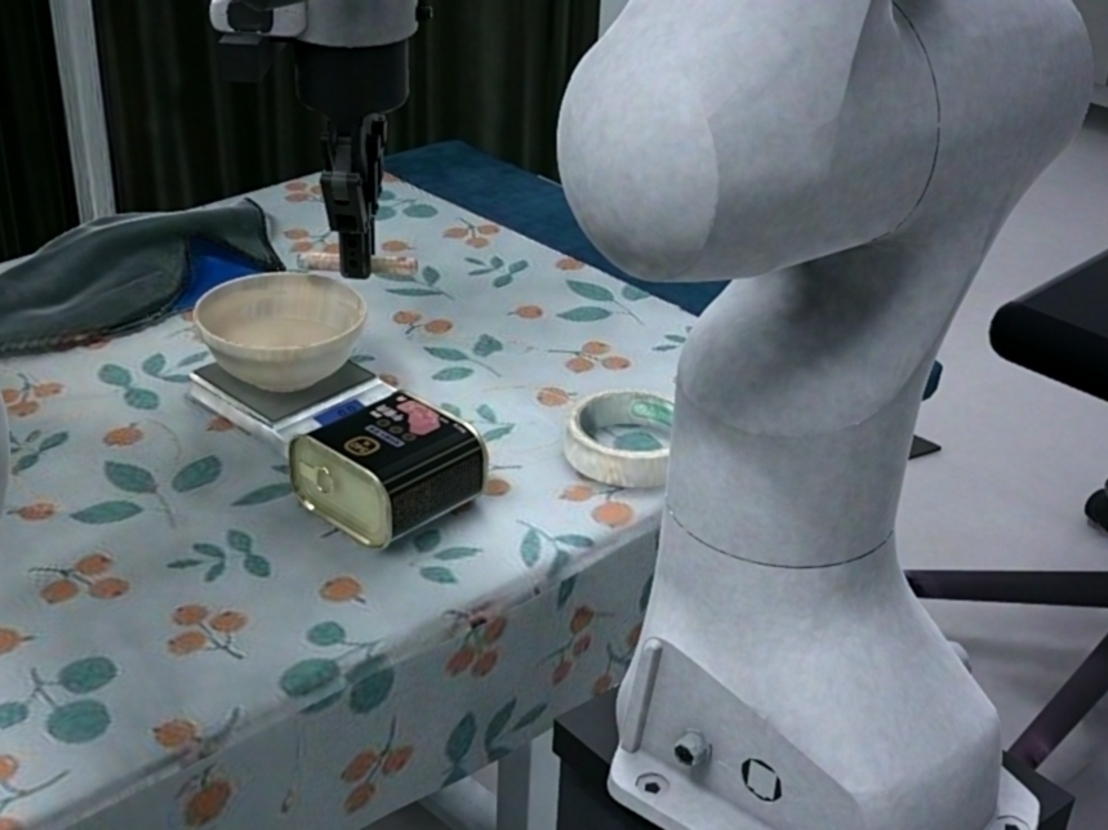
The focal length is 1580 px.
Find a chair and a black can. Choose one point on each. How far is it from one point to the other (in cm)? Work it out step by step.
Chair: pixel (1099, 304), depth ≈ 182.3 cm
Black can: pixel (415, 442), depth ≈ 98.4 cm
Gap across the image ≈ 75.0 cm
Depth gap = 182.3 - 98.4 = 83.9 cm
Straight-line distance = √(gap across the image² + depth gap²) = √(75.0² + 83.9²) = 112.5 cm
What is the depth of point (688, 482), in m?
0.722
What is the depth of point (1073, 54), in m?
0.659
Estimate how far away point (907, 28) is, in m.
0.606
